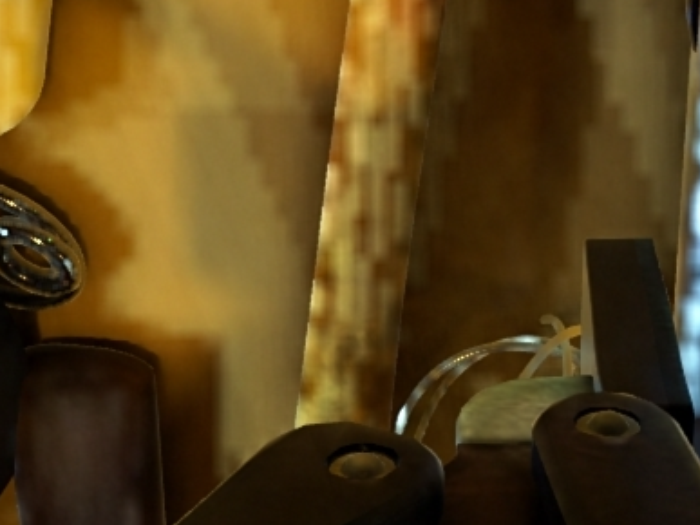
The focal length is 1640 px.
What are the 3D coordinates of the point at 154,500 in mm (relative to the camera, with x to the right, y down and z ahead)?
(-30, 36, 257)

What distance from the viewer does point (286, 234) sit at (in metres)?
0.247

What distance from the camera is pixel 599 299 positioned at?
15.0 centimetres

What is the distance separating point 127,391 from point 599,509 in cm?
14.6

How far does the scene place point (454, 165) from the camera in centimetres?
23.9

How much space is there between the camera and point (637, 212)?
23.8 cm

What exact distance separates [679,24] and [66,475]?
0.375ft

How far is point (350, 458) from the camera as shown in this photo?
119 millimetres

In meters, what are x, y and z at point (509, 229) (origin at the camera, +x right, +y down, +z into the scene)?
(0.024, -0.005, 0.242)

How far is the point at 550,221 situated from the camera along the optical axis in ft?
0.790

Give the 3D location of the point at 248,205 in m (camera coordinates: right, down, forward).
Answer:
(-0.015, -0.009, 0.246)

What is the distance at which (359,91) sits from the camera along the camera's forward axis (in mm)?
222

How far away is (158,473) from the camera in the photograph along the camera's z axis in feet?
0.844

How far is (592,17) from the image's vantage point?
22.8 centimetres
